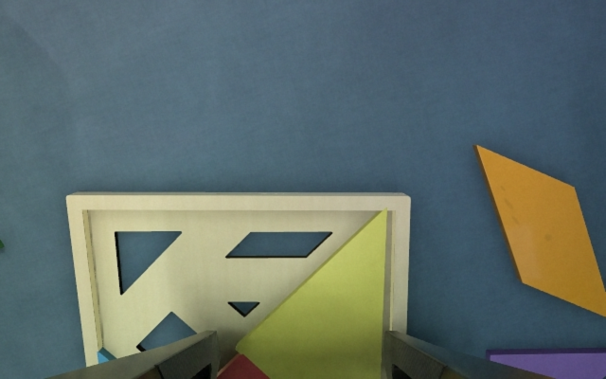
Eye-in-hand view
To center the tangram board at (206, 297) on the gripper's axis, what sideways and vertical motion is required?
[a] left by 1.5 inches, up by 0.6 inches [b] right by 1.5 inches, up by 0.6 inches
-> [a] left by 1.5 inches, up by 0.6 inches
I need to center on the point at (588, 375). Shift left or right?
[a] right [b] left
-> [a] right
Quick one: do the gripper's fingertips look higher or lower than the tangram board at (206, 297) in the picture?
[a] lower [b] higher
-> [a] lower
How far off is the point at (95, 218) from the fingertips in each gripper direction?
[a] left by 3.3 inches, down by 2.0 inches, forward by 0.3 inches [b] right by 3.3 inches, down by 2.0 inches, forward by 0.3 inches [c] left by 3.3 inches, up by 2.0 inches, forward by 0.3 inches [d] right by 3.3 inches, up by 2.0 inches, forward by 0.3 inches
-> [c] left by 3.3 inches, up by 2.0 inches, forward by 0.3 inches
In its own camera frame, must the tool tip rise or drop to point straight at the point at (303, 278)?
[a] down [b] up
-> [b] up
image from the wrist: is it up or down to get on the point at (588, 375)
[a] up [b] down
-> [b] down
